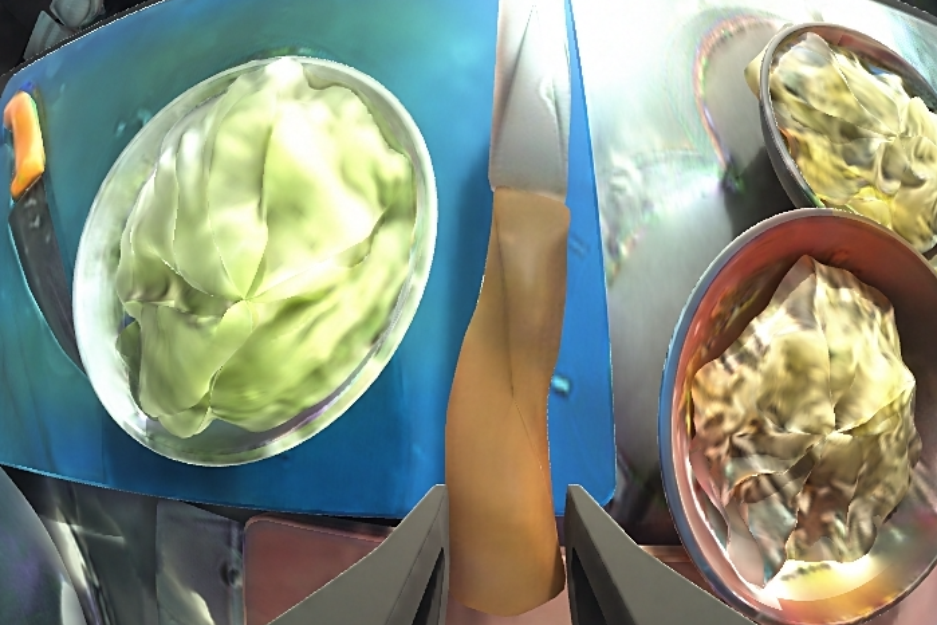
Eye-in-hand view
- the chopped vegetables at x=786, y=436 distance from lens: 19.1 cm
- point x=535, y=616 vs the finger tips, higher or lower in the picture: lower
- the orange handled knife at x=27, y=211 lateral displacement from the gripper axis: 34.2 cm left
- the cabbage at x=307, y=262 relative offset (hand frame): 6.2 cm left, 4.5 cm up, 5.6 cm forward
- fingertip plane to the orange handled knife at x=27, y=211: 15.7 cm
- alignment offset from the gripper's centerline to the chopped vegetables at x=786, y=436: 12.2 cm right, 3.6 cm down
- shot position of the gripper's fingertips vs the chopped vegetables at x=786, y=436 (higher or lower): lower
